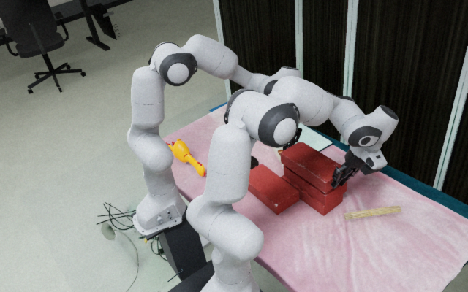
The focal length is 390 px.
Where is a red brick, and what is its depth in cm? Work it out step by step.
Location: (273, 185)
Edges: (261, 201), (281, 178)
Apparent size = √((281 - 261)² + (201 - 178)²) = 30 px
Physical size ≈ 12.8 cm
Depth = focal length × physical size / apparent size = 390 × 12.8 / 30 = 166.4 cm
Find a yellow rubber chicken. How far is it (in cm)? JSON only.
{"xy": [186, 155], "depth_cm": 183.9}
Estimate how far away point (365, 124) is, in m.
1.179
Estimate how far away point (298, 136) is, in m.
1.604
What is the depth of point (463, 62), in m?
1.506
